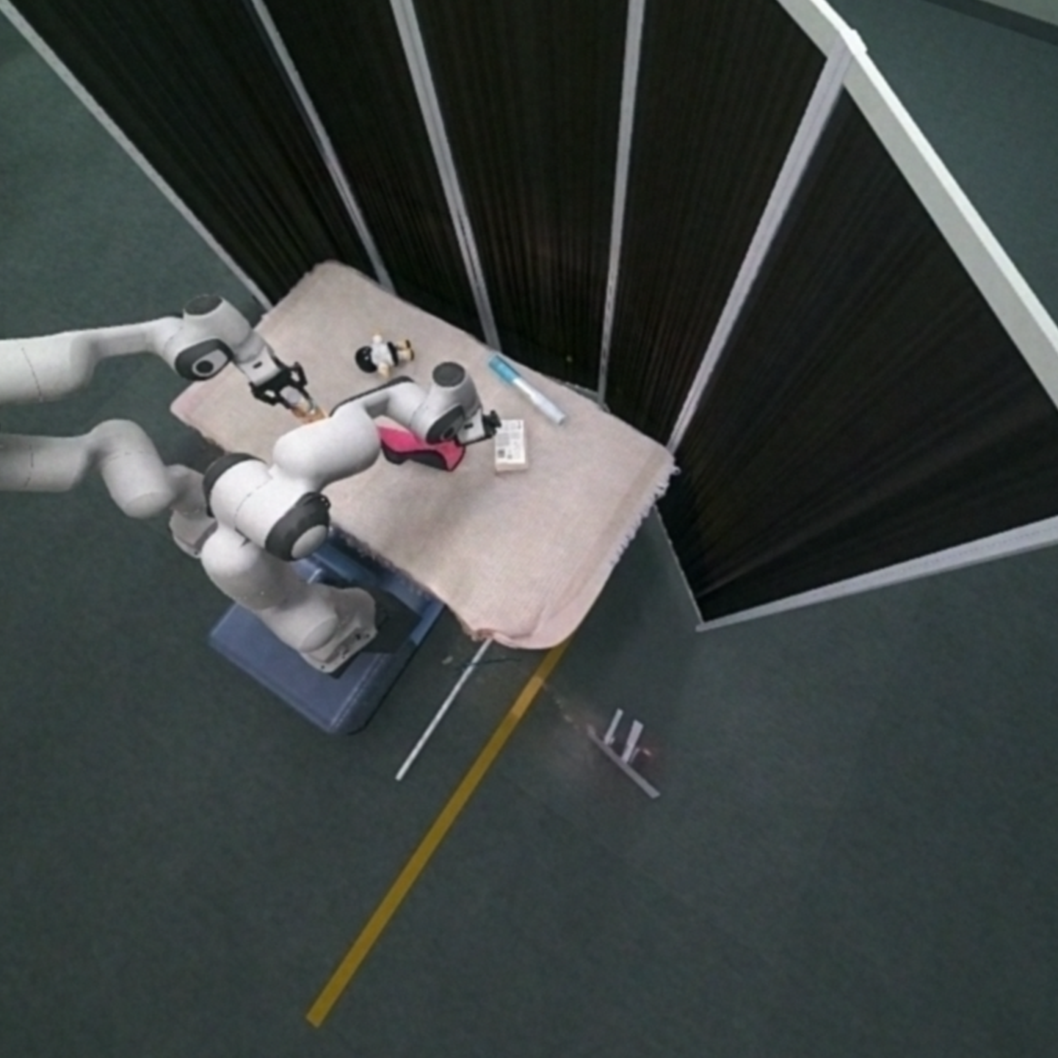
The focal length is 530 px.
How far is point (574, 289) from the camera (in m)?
1.740
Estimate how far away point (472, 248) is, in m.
1.706
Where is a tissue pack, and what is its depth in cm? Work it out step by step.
Pixel: (508, 460)
Edges: (511, 420), (511, 470)
Size in pixels = 470 - 420 = 50 px
Actual size: about 14.8 cm
Distance = focal length * actual size / size in pixels = 530 * 14.8 / 50 = 156.9 cm
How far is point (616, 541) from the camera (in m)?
1.498
